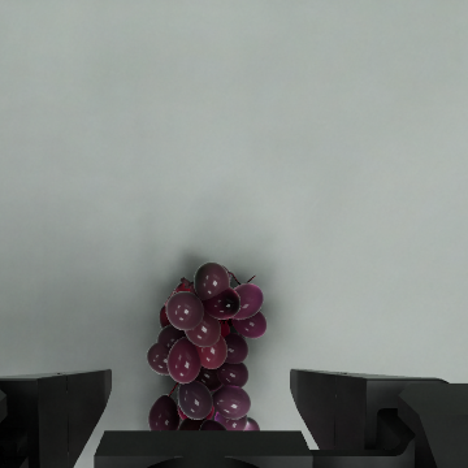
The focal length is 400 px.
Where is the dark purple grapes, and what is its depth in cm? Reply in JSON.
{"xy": [189, 313], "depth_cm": 18.4}
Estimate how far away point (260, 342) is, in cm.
24.5
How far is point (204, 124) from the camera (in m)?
0.212
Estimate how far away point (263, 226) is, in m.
0.229
